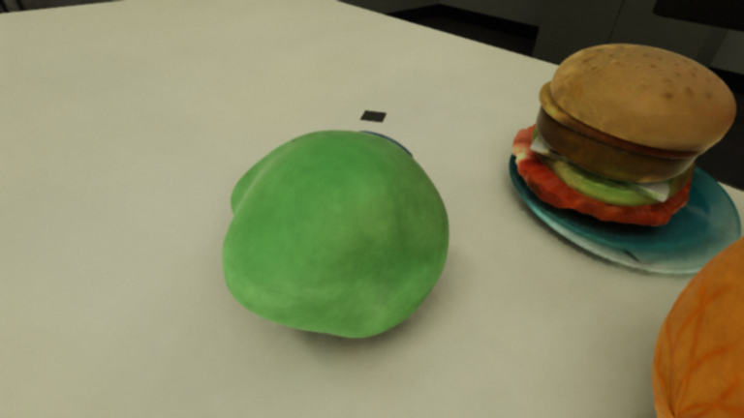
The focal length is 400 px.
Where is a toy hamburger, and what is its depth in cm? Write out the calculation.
Location: (584, 150)
Endpoints: (579, 211), (666, 50)
Size in pixels = √((666 − 579)² + (211 − 50)²) = 183 px
Real size ≈ 7.0 cm
Depth = focal length × real size ÷ size in pixels = 400 × 7.0 ÷ 183 = 15.3 cm
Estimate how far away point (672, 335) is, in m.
0.08
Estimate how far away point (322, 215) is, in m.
0.09
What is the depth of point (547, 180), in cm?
17.2
